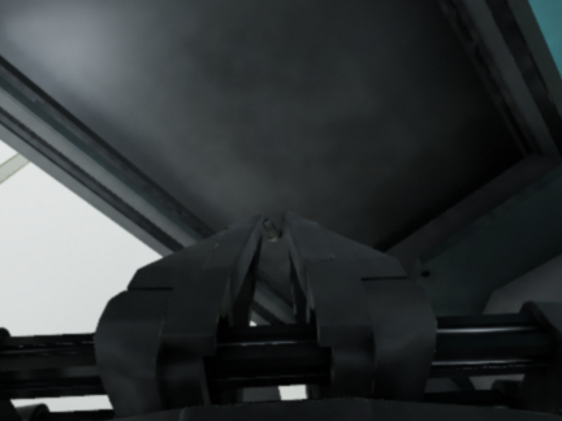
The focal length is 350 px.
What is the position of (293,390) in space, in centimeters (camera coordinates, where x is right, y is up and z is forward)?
(0.6, -9.3, 18.8)

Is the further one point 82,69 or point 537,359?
point 82,69

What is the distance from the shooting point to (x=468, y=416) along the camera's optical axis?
5.8 centimetres

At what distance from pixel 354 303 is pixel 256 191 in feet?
0.370

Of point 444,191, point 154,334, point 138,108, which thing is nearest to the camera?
point 154,334

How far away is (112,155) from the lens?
0.525ft

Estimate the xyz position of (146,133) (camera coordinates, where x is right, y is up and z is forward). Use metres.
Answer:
(-0.064, 0.037, 0.163)

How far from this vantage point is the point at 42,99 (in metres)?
0.144

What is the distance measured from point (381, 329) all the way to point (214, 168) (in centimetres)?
12.3

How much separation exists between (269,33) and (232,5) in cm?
1.8

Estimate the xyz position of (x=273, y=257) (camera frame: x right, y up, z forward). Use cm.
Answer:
(-0.4, -2.7, 20.9)

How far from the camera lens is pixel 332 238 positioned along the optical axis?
4.52 inches

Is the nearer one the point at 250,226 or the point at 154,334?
the point at 154,334

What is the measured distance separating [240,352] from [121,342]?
25 mm

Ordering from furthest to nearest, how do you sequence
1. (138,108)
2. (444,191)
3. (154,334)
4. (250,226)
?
(444,191)
(138,108)
(250,226)
(154,334)

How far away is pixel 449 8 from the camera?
0.138 m

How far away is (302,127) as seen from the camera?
16.8cm

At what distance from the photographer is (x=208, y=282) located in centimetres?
8.6

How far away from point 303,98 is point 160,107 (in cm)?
6.6

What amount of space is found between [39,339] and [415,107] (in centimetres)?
16.8

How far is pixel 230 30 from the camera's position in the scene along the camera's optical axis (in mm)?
142

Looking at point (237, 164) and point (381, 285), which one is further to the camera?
point (237, 164)

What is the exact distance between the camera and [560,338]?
0.267 feet
